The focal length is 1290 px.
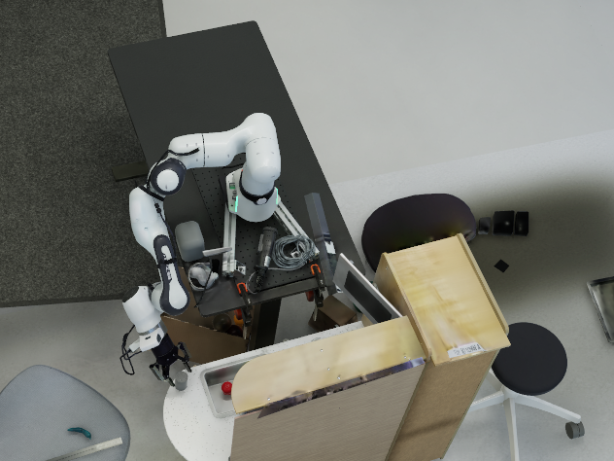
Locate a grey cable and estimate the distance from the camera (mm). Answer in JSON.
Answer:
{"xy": [301, 260], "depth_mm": 4430}

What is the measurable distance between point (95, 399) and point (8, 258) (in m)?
1.04

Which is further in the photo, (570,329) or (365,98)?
(365,98)

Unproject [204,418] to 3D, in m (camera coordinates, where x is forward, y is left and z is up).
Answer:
(4.262, 0.339, -0.622)

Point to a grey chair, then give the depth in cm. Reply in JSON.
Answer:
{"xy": [10, 427], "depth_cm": 426.8}

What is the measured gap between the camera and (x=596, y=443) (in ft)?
16.45

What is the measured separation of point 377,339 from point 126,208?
1703 millimetres

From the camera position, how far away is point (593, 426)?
5053 mm

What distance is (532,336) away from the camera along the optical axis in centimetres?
471.4

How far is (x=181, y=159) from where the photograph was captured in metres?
4.13

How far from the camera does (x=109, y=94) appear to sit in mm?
5656

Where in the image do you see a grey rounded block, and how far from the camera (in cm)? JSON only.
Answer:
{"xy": [187, 238], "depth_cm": 434.9}

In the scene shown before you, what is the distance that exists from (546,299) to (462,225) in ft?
1.53

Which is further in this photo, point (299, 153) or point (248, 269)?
point (299, 153)

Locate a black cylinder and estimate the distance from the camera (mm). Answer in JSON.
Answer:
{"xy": [267, 239], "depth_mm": 4444}

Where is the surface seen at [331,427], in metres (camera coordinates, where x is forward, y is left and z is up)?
(4.174, -0.080, -0.638)

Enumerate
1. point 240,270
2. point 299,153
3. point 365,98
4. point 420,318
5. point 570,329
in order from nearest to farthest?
point 420,318 → point 240,270 → point 299,153 → point 570,329 → point 365,98

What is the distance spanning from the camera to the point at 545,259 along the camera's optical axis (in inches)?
214.84

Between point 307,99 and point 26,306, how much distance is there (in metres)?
1.59

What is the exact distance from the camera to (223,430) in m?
4.25

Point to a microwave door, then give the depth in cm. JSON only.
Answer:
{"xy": [348, 282], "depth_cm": 423.7}

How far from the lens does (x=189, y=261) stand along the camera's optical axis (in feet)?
14.47
